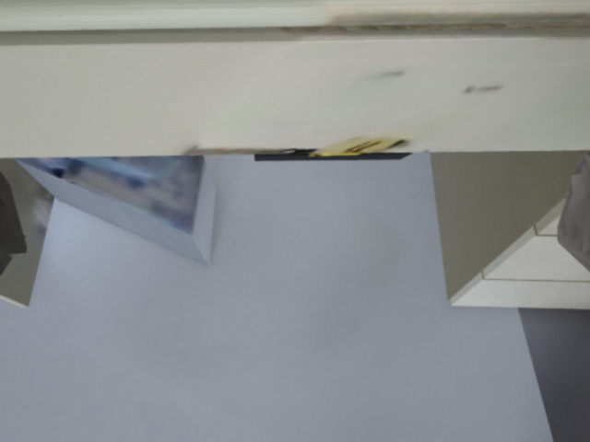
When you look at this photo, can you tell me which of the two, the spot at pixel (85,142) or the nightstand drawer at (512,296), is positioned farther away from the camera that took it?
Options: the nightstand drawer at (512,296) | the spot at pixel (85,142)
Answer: the nightstand drawer at (512,296)
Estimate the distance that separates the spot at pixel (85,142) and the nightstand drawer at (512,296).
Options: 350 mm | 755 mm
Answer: 755 mm
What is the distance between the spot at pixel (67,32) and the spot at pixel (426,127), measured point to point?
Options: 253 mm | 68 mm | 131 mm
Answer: 253 mm
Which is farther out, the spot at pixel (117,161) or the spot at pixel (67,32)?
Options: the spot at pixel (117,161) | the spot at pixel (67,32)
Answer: the spot at pixel (117,161)
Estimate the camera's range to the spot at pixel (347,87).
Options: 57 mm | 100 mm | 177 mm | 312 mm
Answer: 312 mm
